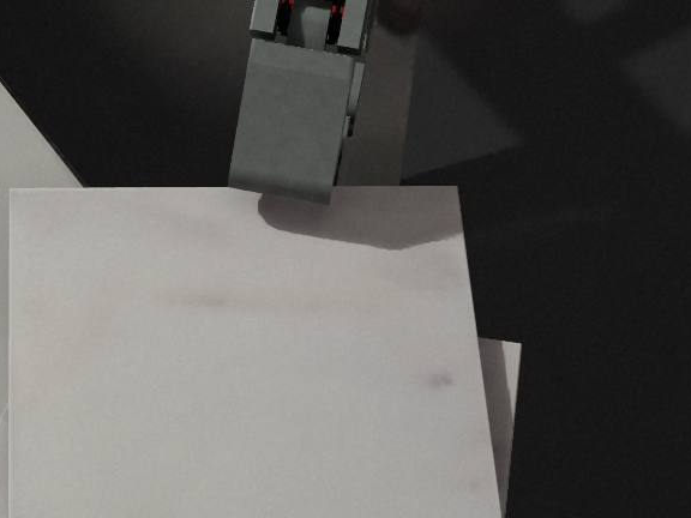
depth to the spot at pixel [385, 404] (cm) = 86.3
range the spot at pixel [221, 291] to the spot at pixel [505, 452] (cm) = 10.7
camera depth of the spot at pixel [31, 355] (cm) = 86.4
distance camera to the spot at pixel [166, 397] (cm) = 85.8
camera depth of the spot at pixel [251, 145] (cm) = 88.8
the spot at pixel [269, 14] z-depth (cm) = 88.0
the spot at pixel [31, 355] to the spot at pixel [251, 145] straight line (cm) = 10.0
